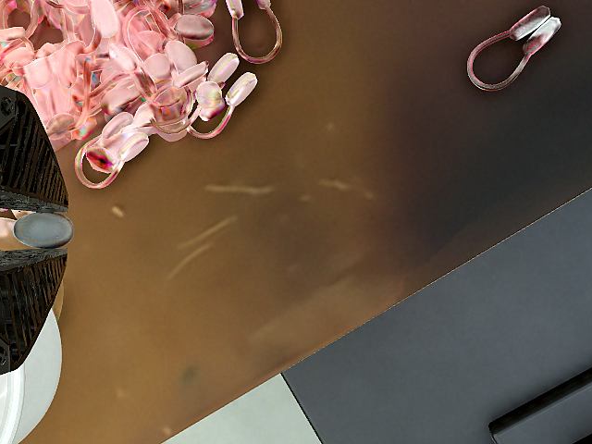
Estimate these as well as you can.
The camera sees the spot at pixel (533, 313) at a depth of 627mm.
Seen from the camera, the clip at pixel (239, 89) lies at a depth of 262mm.
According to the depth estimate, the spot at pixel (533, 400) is 621mm from the camera.
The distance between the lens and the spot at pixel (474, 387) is 636mm.
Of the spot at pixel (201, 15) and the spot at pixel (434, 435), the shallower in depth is the spot at pixel (201, 15).
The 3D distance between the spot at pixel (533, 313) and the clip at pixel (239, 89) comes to 480mm.
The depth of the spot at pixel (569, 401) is 591mm.
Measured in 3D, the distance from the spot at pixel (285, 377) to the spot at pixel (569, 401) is 291mm.
